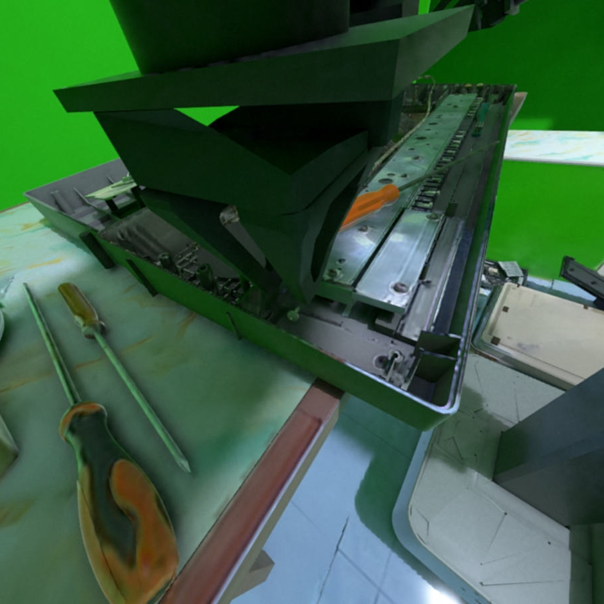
**Could you tell me how far apart pixel (436,560) and the orange handled screwdriver at (369,201) really are? In millimetres, please. Spell it out.**
six hundred ninety-three millimetres

**pixel (436,560) vs the orange handled screwdriver at (369,201), which is further away**
pixel (436,560)

**camera to pixel (65,346) distance pls
In millimetres, please. Spell it out.**
one hundred sixty-eight millimetres

**What's the depth to pixel (416,35)? In millimetres, please. Spell it out.**
thirty-two millimetres

